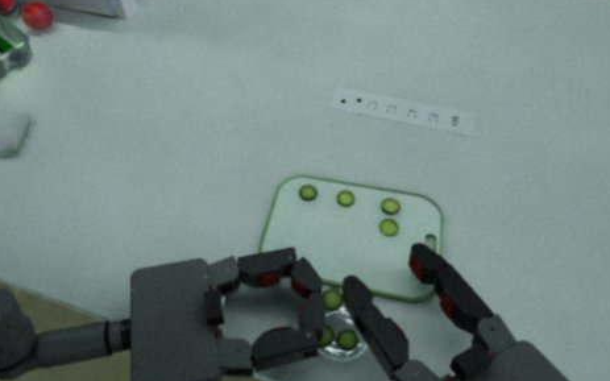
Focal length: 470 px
The flat block at 4,133 or the clear rectangular dish at 17,40: which one is farther away from the camera? -> clear rectangular dish
Work out how far the white power strip at 389,106 is from the camera's viewpoint. Answer in centimetres. A rough figure will do. Number only. -> 101
Point 550,179 is how far from the camera, in centimetres? A rough figure will do. Number only. -> 89
What distance is point 353,290 from the camera at, in centimetres? A rough figure will do. Number only. -> 68
